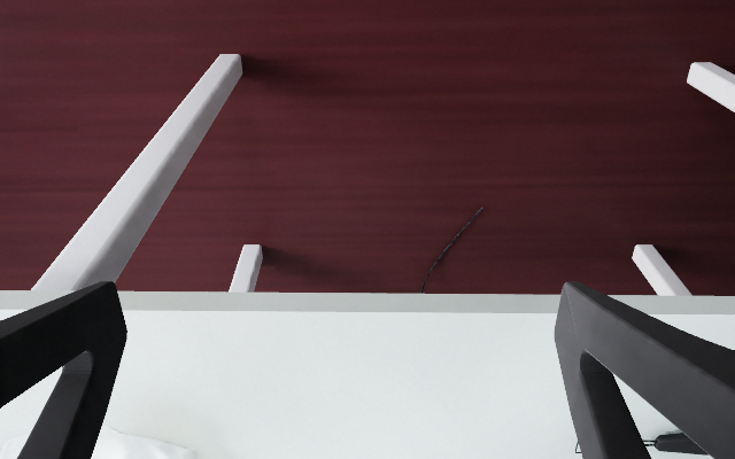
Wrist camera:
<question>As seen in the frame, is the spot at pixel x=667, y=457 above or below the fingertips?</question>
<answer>below</answer>
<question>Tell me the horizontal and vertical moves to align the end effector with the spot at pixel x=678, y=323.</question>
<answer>184 mm to the right, then 144 mm down</answer>
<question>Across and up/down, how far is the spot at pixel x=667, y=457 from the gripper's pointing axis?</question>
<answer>208 mm to the right, then 259 mm down</answer>
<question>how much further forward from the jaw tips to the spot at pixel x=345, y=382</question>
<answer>171 mm</answer>
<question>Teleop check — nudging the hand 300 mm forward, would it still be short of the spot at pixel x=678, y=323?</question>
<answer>no</answer>
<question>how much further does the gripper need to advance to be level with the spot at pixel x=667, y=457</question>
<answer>173 mm</answer>
